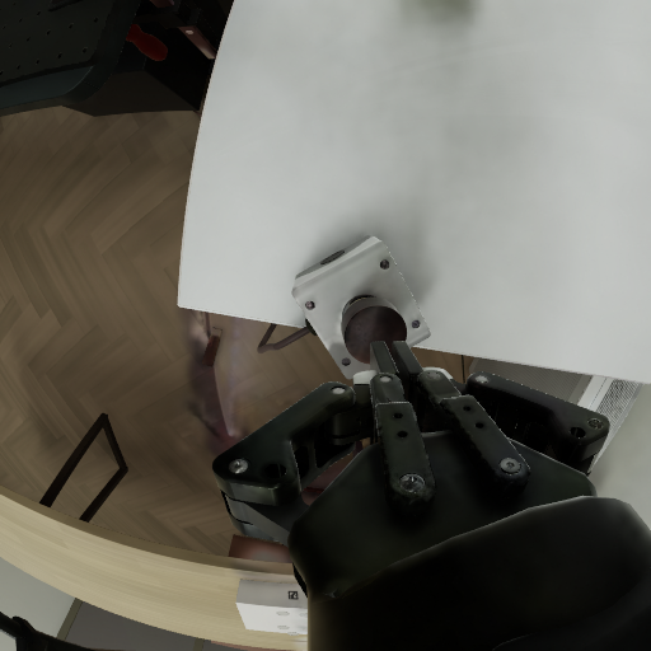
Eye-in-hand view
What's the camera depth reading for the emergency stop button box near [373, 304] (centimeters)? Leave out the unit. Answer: 19.0
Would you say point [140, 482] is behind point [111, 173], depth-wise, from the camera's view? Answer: Yes
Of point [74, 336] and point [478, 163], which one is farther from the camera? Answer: point [74, 336]
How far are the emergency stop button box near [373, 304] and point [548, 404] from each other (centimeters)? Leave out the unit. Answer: 11.3
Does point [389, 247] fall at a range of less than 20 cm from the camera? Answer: No
